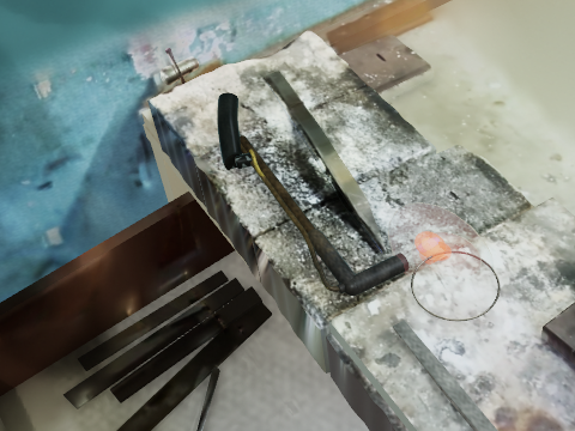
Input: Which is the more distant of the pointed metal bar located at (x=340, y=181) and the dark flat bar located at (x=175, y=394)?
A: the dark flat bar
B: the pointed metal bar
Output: A: the dark flat bar
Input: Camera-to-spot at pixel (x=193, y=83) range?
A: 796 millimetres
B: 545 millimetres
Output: A: 796 millimetres
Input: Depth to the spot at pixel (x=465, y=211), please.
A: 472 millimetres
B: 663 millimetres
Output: B: 663 millimetres
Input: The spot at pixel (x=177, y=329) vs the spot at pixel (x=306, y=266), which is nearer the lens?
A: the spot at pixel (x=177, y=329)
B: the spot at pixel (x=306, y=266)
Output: B: the spot at pixel (x=306, y=266)
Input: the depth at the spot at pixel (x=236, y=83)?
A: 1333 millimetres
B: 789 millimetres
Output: B: 789 millimetres
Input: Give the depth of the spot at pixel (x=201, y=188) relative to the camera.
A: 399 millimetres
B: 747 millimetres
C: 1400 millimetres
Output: B: 747 millimetres
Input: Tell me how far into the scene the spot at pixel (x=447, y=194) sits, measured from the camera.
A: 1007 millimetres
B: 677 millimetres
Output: B: 677 millimetres
